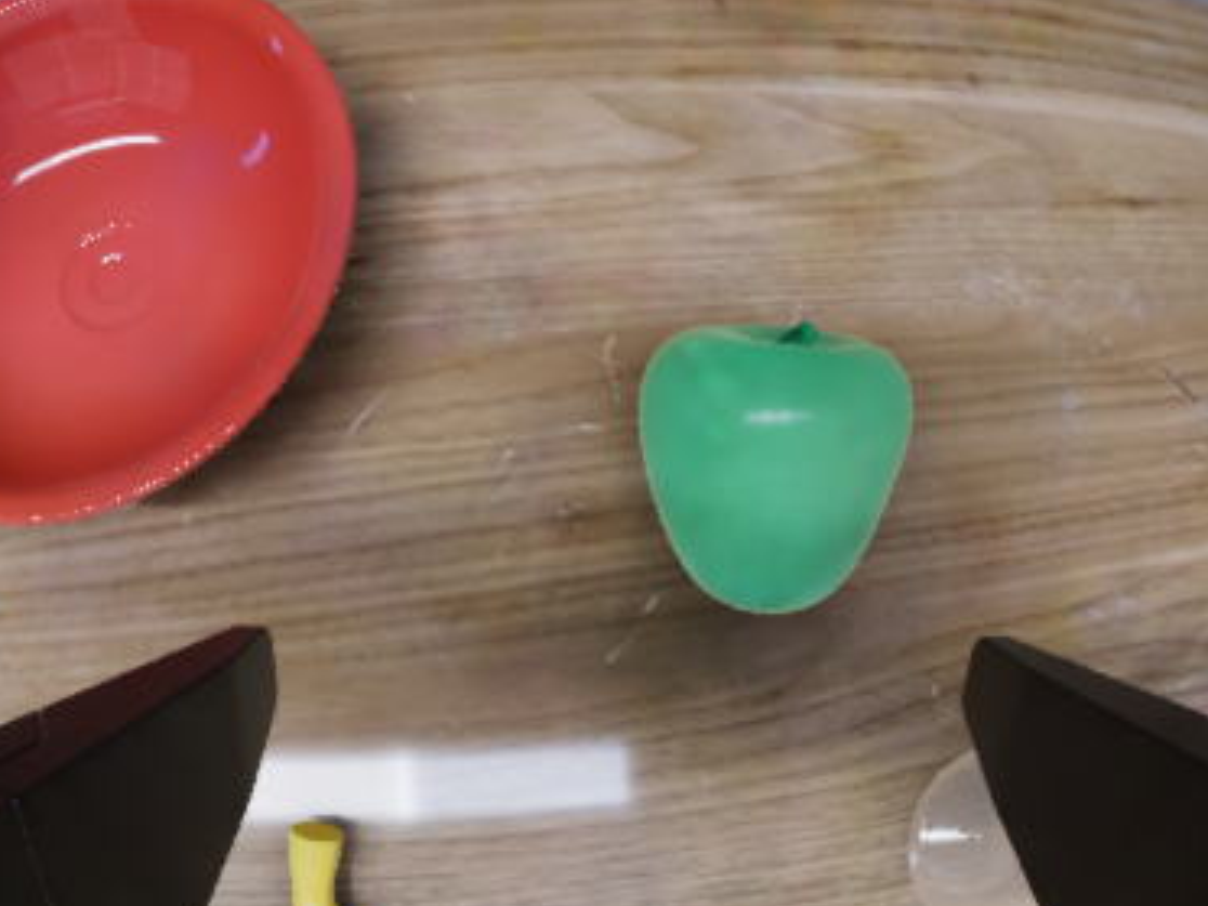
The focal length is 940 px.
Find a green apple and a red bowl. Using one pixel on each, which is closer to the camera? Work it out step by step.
Green apple: at (761, 530), depth ≈ 21.3 cm
Red bowl: at (183, 170), depth ≈ 26.4 cm
Comparison: 21.3 < 26.4
Closer: green apple
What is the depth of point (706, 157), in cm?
28.8
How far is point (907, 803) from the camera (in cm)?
26.1
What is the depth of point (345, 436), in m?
0.26
